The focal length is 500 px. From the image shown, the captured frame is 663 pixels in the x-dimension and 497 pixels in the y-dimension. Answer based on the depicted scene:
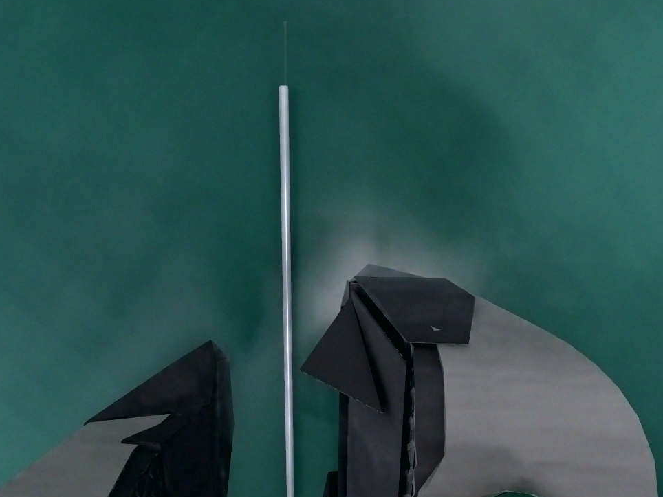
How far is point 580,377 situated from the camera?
0.142 feet

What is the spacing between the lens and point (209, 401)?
66 mm

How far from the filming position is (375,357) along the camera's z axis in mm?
53

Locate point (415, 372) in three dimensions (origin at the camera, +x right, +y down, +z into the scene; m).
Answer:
(0.007, 0.011, 0.044)

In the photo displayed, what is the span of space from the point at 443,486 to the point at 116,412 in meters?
0.043

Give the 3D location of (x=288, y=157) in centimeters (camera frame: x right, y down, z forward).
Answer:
(-0.8, -1.6, 8.9)

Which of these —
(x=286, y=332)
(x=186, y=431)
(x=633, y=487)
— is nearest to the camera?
(x=633, y=487)

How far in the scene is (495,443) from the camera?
0.135ft

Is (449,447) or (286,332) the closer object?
(449,447)

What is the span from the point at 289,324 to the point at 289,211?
2.3cm

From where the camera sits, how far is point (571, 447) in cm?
4.1

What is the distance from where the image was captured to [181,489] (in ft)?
0.203

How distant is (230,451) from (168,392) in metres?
0.021

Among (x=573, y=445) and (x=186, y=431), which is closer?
(x=573, y=445)

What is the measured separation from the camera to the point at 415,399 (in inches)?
1.68

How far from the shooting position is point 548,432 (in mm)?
41

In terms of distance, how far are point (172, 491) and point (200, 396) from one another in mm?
12
